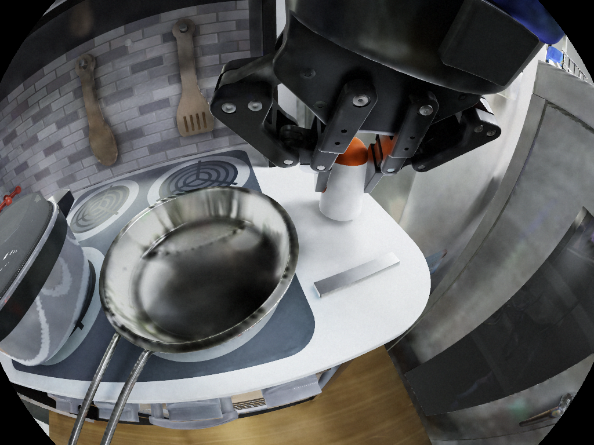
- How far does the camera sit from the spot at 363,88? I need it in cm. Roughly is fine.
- Approximately 6 centimetres
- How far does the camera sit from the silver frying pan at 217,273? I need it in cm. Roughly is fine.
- Approximately 13 centimetres
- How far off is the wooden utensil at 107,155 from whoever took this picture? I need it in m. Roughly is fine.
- Approximately 0.22 metres
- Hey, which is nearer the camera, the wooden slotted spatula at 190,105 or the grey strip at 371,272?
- The grey strip
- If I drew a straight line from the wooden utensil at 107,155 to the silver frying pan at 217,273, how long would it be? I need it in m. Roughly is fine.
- Approximately 0.25 metres
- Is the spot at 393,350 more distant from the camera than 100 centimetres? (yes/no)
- No
